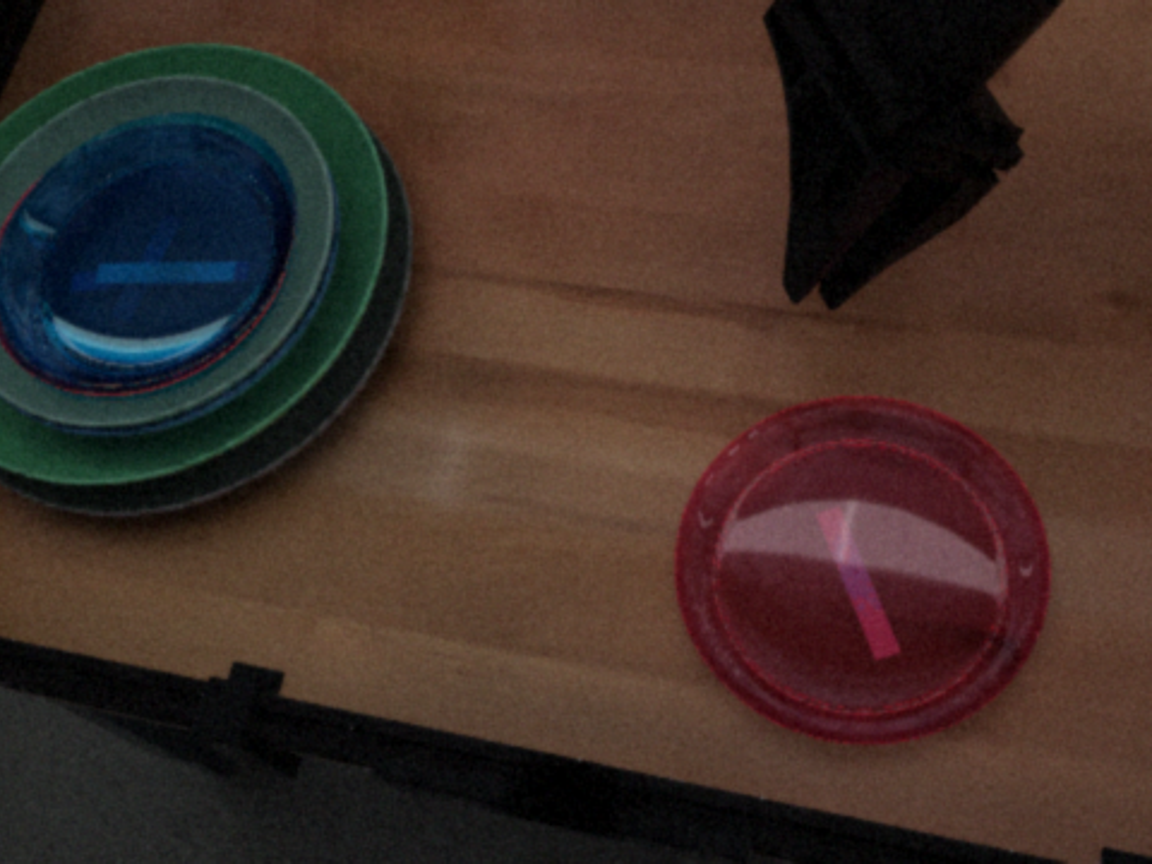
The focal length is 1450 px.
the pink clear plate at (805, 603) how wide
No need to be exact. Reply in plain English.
Something like 16 centimeters.

